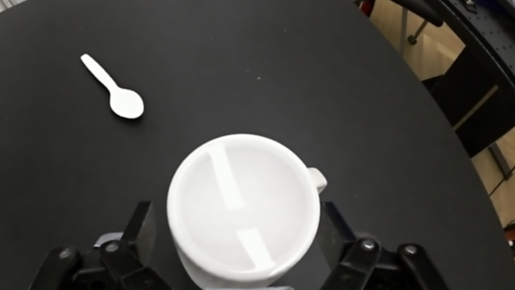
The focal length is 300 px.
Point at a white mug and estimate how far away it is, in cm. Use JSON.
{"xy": [218, 220], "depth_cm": 12.7}
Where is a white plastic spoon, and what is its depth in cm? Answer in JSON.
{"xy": [127, 106], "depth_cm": 30.7}
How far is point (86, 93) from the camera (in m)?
0.319
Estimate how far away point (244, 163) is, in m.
0.138
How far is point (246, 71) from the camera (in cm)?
32.9
